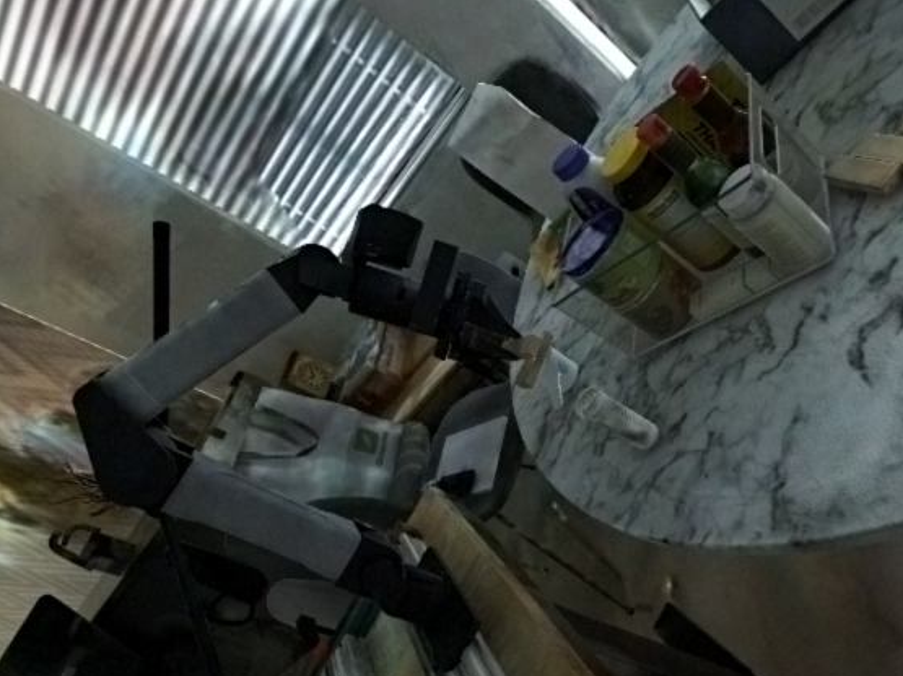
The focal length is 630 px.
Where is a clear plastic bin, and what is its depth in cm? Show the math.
Location: (685, 285)
Edges: (615, 347), (811, 144)
Size in the image = sqrt((811 - 615)^2 + (347 - 144)^2) = 282 px
Actual size: about 27.6 cm
Depth = focal length * actual size / size in the image = 630 * 27.6 / 282 = 61.7 cm
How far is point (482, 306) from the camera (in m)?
0.706
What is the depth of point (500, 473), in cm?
146.4
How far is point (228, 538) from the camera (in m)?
1.813
